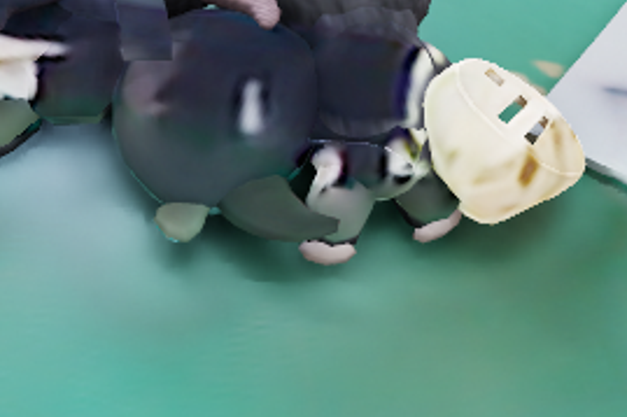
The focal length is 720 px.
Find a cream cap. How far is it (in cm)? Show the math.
Location: (453, 122)
Edge pixels: (448, 68), (538, 202)
Size in the image = √((538 - 448)² + (202 - 68)²) = 161 px
Actual size ≈ 5.0 cm
Depth = focal length · actual size / size in the image = 720 · 5.0 / 161 = 22.4 cm
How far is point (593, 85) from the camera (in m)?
0.289
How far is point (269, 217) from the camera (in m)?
0.201
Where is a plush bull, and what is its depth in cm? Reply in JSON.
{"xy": [362, 40], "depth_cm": 22.3}
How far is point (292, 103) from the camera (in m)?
0.211
